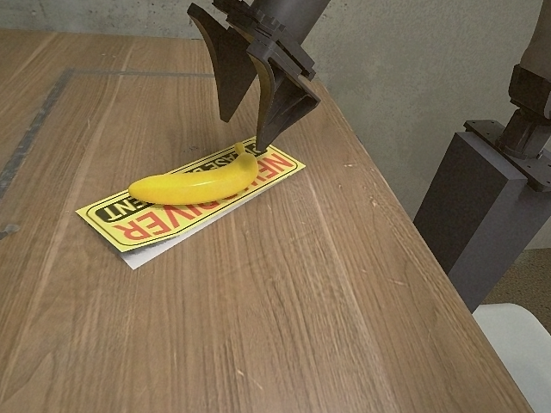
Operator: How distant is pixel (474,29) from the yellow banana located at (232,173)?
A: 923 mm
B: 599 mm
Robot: A: 923 mm
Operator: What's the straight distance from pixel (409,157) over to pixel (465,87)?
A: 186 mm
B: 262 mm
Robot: B: 262 mm
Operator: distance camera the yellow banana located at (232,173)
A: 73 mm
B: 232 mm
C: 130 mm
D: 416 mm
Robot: D: 416 mm
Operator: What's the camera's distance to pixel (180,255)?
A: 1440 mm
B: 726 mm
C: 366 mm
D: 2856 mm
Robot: C: 366 mm
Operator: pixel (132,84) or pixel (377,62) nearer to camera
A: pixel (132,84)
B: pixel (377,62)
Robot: A: pixel (132,84)
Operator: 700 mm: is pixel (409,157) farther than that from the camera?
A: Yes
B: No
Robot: A: Yes
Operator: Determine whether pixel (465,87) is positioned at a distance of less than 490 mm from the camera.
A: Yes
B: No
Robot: B: No
